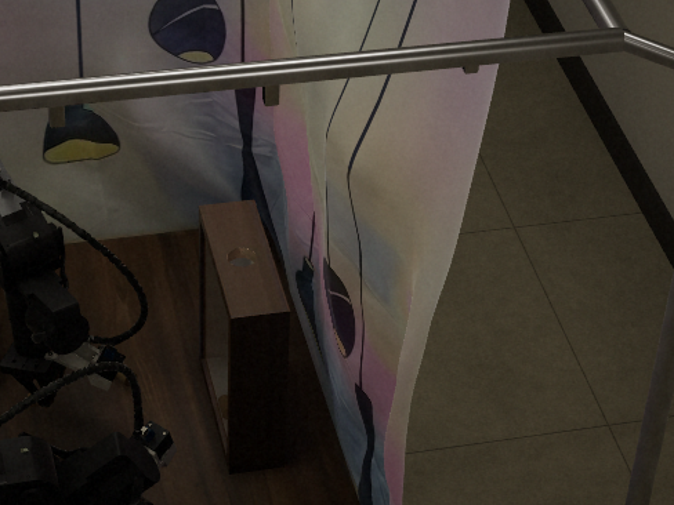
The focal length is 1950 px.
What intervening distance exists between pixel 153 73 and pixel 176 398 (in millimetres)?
1217

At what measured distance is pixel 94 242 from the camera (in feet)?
7.57

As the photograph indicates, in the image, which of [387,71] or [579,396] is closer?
[387,71]

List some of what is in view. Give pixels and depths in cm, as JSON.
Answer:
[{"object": "brown wooden box", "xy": [257, 436], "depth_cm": 248.0}]

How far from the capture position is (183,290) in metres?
2.79

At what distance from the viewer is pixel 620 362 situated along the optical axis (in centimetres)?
380.3

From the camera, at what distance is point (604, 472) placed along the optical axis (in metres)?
3.57

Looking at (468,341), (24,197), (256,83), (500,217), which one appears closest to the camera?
(256,83)

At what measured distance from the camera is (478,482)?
3538mm

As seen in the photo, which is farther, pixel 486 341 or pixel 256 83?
pixel 486 341

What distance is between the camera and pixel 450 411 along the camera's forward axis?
3675mm

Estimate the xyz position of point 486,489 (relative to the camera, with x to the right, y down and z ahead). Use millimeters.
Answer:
(272, 430, 3526)

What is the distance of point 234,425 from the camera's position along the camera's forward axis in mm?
2457

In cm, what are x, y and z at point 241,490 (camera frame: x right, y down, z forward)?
(-12.3, 30.5, 249.2)

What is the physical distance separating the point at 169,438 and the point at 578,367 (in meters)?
1.73

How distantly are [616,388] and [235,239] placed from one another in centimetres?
148.1

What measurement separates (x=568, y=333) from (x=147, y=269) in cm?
128.4

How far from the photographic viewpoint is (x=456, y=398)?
370.5cm
